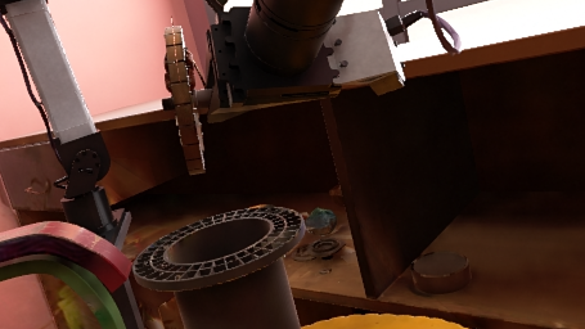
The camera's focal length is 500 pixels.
The estimated width of the round tin near 450,278 is 3.1 inches.
Between the round tin near 450,278 and the brown motor stator, the more distant from the lens is the round tin.
